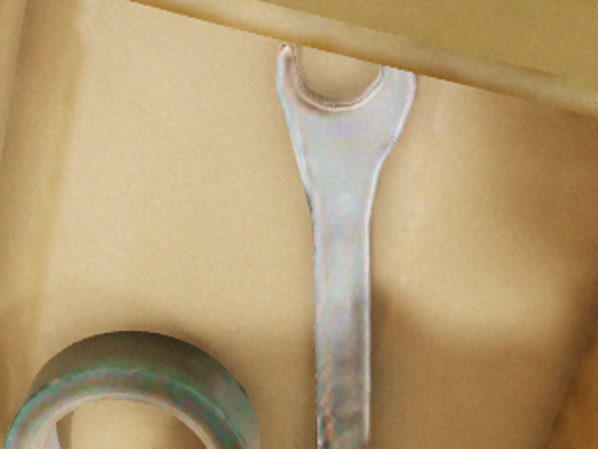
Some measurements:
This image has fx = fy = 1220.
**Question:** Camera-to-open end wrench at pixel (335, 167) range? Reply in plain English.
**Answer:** The camera is 233 millimeters from the open end wrench at pixel (335, 167).

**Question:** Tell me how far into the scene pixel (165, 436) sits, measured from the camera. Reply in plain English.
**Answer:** It's roughly 266 millimeters from the lens.

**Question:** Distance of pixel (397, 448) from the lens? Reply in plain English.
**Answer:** About 263 millimeters from the camera.

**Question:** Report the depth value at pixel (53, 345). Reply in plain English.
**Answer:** The camera is 259 millimeters from pixel (53, 345).

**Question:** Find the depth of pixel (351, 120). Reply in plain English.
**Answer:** 229 millimeters from the camera.

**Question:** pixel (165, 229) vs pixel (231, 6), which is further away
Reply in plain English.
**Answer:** Pixel (165, 229).

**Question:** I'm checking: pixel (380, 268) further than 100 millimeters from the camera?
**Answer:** Yes.

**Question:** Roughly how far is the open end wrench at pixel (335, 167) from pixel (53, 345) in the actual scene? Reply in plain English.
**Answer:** Best guess: 73 millimeters.

